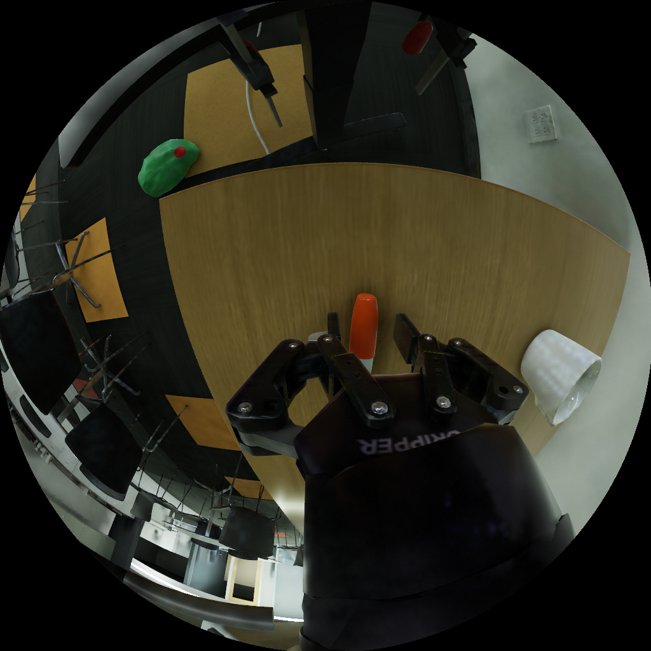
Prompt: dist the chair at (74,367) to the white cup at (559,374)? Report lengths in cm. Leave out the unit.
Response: 141.7

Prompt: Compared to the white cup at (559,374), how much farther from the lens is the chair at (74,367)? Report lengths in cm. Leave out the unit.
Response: 39.8

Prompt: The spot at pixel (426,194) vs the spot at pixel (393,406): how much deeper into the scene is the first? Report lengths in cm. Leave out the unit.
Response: 6.5

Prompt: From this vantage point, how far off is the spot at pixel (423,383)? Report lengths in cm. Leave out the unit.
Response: 9.2

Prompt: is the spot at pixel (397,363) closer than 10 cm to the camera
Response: nope

